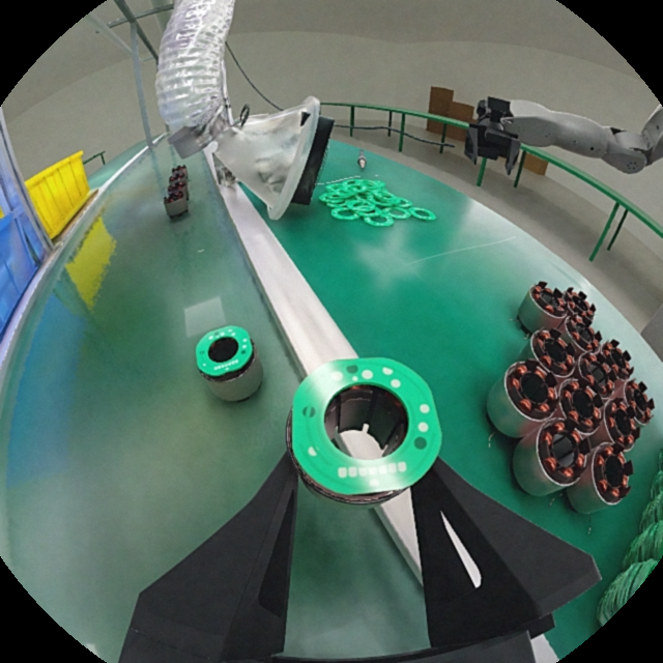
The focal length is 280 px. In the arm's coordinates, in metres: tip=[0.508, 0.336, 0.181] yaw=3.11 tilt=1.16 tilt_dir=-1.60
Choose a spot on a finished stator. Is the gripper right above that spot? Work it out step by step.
Finished stator: pixel (227, 346)
Where the gripper would land: (344, 488)
Error right in the picture ≈ -0.087 m
Error up in the picture ≈ 0.092 m
Picture right, in the arm's axes = (cos(yaw), sin(yaw)) = (cos(3.11), sin(3.11)) = (-1.000, 0.032)
Picture up, in the arm's axes = (-sin(yaw), cos(yaw)) = (-0.032, -1.000)
Move = error right × picture right + error up × picture up = -0.087 × (-1.000, 0.032) + 0.092 × (-0.032, -1.000) = (0.084, -0.095) m
Goal = tip + move = (0.508, 0.336) + (0.084, -0.095) = (0.592, 0.241) m
Distance to move = √(0.084² + (-0.095)²) = 0.127 m
Lined up (within 0.02 m)? 0.127 ≥ 0.02, so no
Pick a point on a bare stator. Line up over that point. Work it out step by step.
Bare stator: pixel (525, 381)
Where the gripper would land: (344, 488)
Error right in the picture ≈ 0.125 m
Error up in the picture ≈ 0.048 m
Picture right, in the arm's axes = (cos(yaw), sin(yaw)) = (cos(3.11), sin(3.11)) = (-1.000, 0.032)
Picture up, in the arm's axes = (-sin(yaw), cos(yaw)) = (-0.032, -1.000)
Move = error right × picture right + error up × picture up = 0.125 × (-1.000, 0.032) + 0.048 × (-0.032, -1.000) = (-0.127, -0.044) m
Goal = tip + move = (0.508, 0.336) + (-0.127, -0.044) = (0.381, 0.292) m
Distance to move = √((-0.127)² + (-0.044)²) = 0.134 m
Lined up before moving (within 0.02 m)? 0.134 ≥ 0.02, so no
